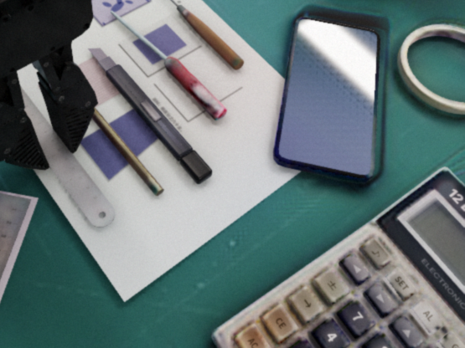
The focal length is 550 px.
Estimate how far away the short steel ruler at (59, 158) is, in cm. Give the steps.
Real span ≈ 1.9 cm
Opposite edges: (49, 166), (70, 151)
Apparent span = √((70 - 49)² + (166 - 151)²) = 26 px
Distance = focal length × real span / apparent span = 550 × 1.9 / 26 = 40.2 cm
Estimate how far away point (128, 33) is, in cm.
48.8
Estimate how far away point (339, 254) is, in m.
0.365
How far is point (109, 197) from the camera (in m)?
0.399
